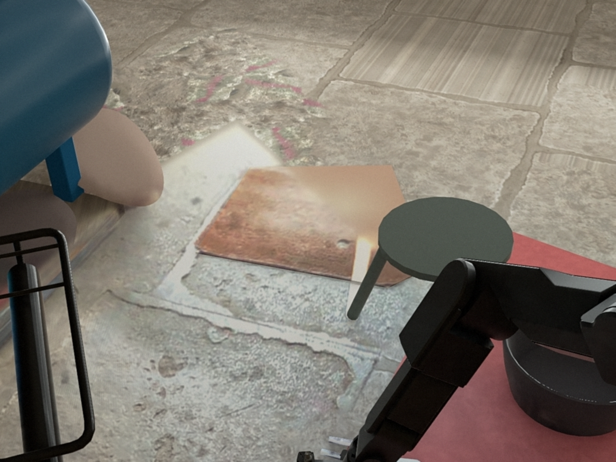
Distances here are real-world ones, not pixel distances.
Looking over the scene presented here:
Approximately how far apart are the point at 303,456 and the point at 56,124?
111.7cm

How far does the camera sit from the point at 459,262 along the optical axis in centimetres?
119.8

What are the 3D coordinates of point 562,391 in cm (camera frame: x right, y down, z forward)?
(52.4, 32.9, 174.5)

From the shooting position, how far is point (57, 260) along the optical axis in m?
2.054

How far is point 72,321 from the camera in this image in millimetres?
1086

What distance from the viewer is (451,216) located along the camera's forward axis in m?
1.689

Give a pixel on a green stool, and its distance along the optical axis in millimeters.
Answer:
(419, 249), 1606 millimeters

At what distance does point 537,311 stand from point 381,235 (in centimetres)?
63.8

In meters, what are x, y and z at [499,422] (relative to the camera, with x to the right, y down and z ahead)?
(0.381, 0.382, 1.690)

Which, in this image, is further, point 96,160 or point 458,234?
point 96,160

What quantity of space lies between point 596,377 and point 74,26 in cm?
147.1

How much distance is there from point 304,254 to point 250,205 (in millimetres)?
273

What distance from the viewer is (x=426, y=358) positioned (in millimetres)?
1203

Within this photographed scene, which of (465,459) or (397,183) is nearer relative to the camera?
(465,459)

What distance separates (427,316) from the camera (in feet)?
4.009

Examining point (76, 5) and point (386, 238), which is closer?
point (386, 238)

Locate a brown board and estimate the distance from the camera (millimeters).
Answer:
[268, 214], 2302 millimeters

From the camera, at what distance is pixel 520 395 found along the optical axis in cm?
167.6

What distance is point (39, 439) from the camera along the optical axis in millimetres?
996
